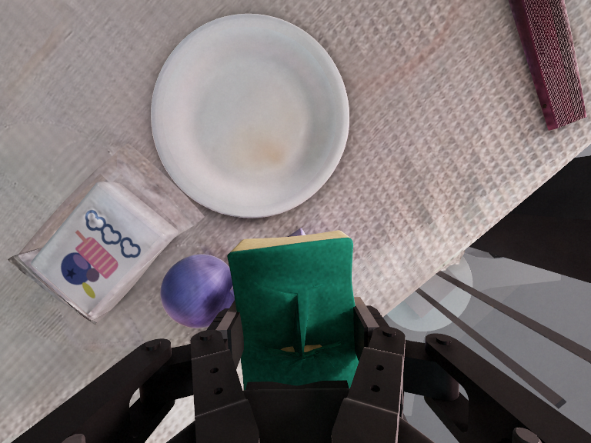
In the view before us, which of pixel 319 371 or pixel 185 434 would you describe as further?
pixel 319 371

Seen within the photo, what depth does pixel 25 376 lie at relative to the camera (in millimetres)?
274

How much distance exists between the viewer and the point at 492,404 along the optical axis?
0.232ft

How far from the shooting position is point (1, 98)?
24.7 centimetres

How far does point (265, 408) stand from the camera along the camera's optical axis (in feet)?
0.23

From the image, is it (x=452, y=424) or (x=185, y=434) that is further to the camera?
(x=452, y=424)

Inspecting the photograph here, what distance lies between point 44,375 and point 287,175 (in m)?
0.33

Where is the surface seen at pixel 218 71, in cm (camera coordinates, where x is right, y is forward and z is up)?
(-7.0, 24.0, 13.7)

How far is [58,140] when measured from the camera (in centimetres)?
25.0

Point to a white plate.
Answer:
(278, 109)

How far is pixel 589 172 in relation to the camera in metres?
0.39

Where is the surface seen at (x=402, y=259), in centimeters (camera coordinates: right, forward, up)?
(10.4, 25.6, -3.7)

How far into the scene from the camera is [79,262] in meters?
0.23

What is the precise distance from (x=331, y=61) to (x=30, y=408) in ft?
1.50

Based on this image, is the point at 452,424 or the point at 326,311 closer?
the point at 452,424

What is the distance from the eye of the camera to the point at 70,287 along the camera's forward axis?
9.16 inches

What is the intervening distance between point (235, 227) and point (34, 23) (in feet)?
0.85

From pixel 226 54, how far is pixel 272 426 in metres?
0.27

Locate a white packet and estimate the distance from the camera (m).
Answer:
(147,204), 0.229 m
